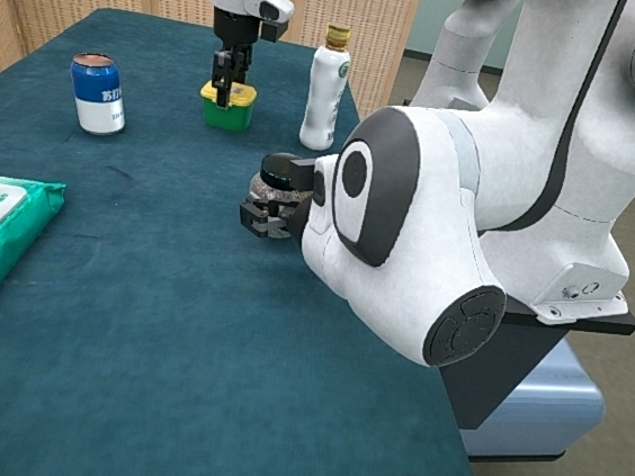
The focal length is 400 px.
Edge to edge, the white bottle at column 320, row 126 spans 2.2 inches.
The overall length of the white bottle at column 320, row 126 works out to 7.9 inches.
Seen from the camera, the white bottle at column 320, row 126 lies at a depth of 28.5 inches.
